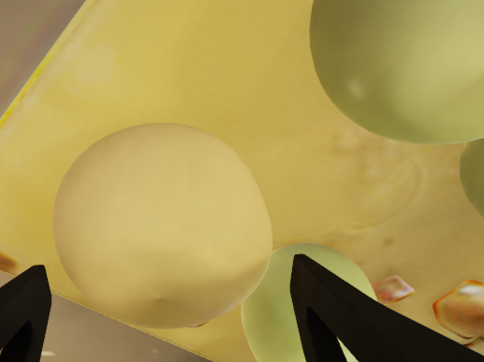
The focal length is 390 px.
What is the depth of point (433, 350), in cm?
6.3
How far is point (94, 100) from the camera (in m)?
0.126
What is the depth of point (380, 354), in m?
0.068
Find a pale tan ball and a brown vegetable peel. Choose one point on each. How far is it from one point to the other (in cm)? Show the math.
Pale tan ball: at (156, 239), depth: about 9.0 cm
Brown vegetable peel: at (480, 303), depth: about 19.7 cm
Gap in the image plane: about 16.2 cm
Depth gap = 19.7 - 9.0 = 10.7 cm
Distance = sqrt(gap in the image plane^2 + depth gap^2) = sqrt(16.2^2 + 10.7^2) = 19.4 cm
